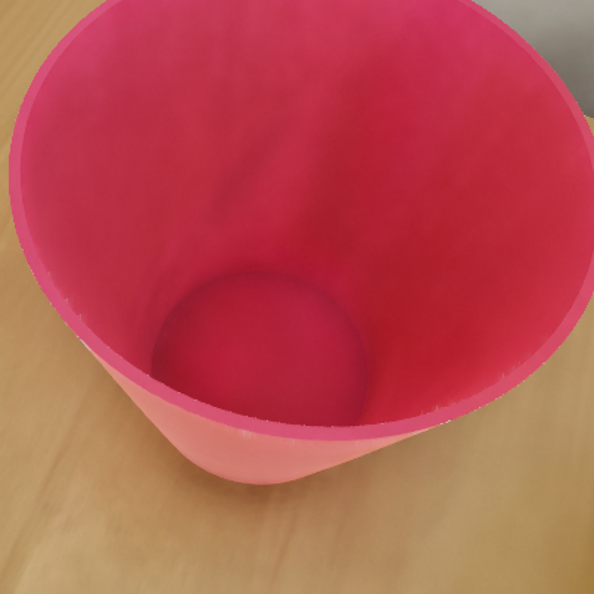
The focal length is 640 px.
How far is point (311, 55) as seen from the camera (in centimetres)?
11.6

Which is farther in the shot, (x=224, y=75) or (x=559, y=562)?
(x=559, y=562)

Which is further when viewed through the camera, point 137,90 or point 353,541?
point 353,541

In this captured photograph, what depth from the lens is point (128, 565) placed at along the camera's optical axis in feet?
0.447

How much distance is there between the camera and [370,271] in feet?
0.495

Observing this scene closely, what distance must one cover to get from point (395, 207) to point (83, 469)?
9.1cm

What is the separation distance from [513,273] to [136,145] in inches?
2.65

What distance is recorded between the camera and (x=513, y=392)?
167mm

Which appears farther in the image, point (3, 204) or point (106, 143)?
point (3, 204)

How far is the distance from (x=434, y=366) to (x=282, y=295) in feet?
0.184

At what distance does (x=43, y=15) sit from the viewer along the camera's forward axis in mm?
206

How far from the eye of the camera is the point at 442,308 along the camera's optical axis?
126 millimetres

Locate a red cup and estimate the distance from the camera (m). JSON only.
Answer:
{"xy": [182, 183], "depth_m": 0.132}

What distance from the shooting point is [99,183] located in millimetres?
108

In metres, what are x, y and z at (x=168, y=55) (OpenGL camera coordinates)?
(-0.021, 0.040, -0.106)

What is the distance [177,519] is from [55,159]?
87 millimetres

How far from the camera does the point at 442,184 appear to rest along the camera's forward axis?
122mm

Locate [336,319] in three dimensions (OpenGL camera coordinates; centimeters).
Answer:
(1.0, -0.6, -16.6)
